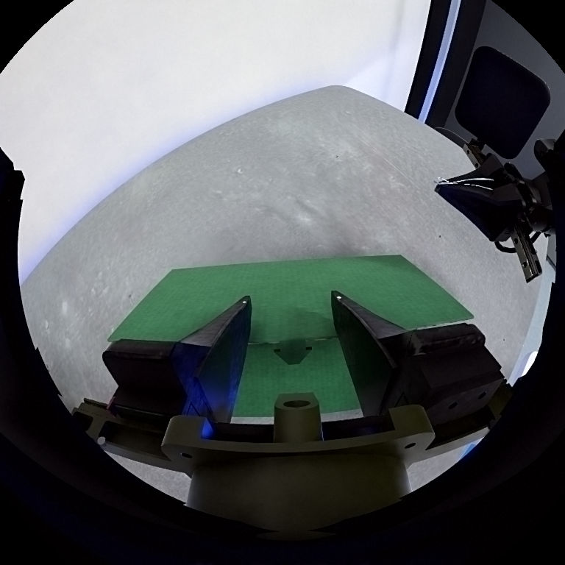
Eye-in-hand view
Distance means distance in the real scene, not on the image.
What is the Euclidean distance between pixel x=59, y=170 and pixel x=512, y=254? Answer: roughly 92.2 cm
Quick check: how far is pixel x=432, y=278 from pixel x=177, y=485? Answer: roughly 46.0 cm
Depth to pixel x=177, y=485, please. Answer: roughly 21.3 cm
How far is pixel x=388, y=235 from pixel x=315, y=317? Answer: roughly 26.5 cm
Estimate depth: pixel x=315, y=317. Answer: roughly 14.4 cm
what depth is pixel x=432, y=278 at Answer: roughly 31.4 cm
